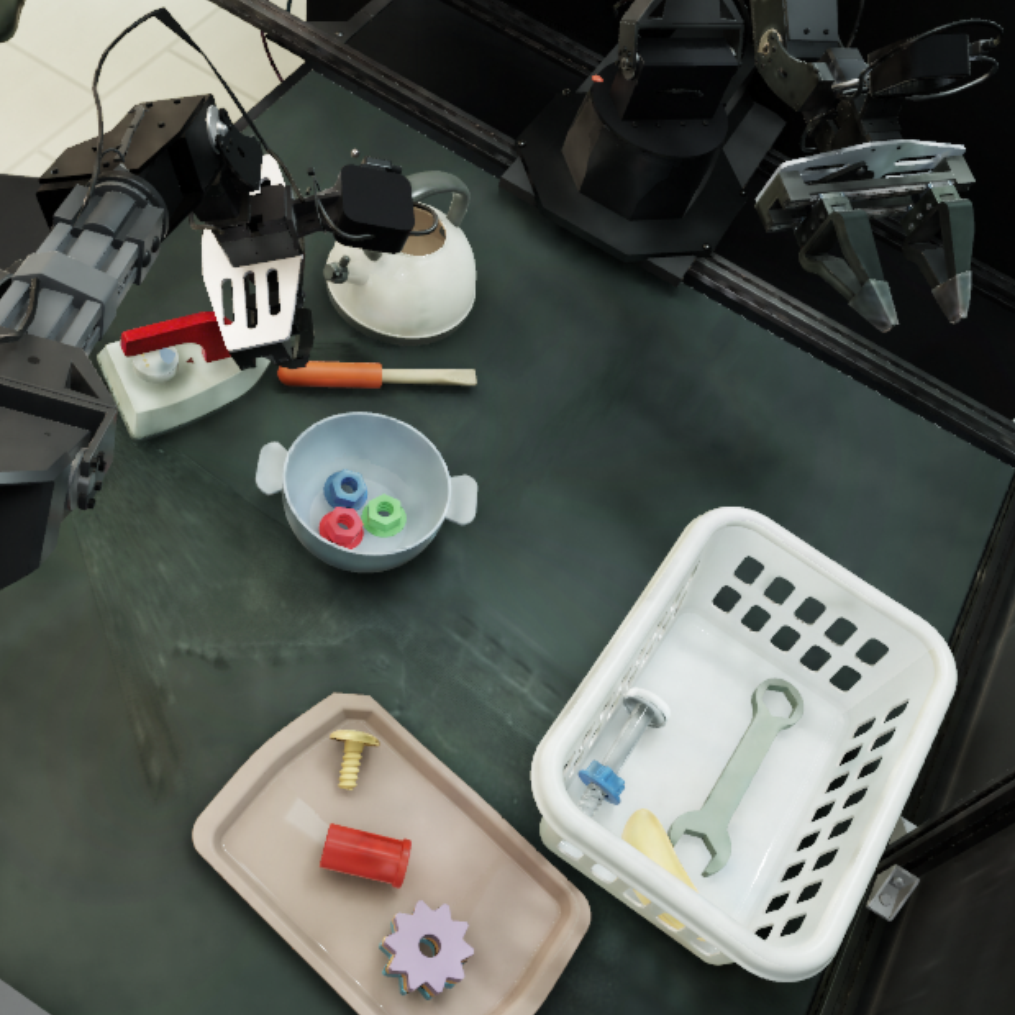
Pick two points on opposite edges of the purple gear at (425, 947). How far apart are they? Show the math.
Actual size ≈ 5.4 cm
Edges: (383, 942), (473, 953)
Size in the image = √((473 - 383)² + (953 - 942)²) = 91 px
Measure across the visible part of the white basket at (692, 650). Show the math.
Actual size ≈ 26.8 cm
Edges: (642, 916), (865, 582)
Size in the image = √((865 - 642)² + (916 - 582)²) = 402 px
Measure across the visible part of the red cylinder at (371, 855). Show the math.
Actual size ≈ 5.2 cm
Edges: (324, 844), (408, 864)
Size in the image = √((408 - 324)² + (864 - 844)²) = 86 px
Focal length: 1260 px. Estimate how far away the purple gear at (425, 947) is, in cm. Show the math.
Depth = focal length × actual size / size in the image = 1260 × 5.4 / 91 = 74.8 cm
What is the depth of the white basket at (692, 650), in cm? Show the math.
Depth = focal length × actual size / size in the image = 1260 × 26.8 / 402 = 84.0 cm
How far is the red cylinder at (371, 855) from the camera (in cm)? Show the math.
Depth = focal length × actual size / size in the image = 1260 × 5.2 / 86 = 76.2 cm
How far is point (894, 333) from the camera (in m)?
1.154
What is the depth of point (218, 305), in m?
0.811
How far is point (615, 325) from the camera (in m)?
1.086
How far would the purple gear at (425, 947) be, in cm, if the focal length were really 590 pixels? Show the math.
Depth = focal length × actual size / size in the image = 590 × 5.4 / 91 = 35.0 cm
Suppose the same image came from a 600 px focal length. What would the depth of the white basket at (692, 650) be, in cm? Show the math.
Depth = focal length × actual size / size in the image = 600 × 26.8 / 402 = 40.0 cm
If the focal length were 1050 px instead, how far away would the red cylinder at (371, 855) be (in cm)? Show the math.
Depth = focal length × actual size / size in the image = 1050 × 5.2 / 86 = 63.5 cm
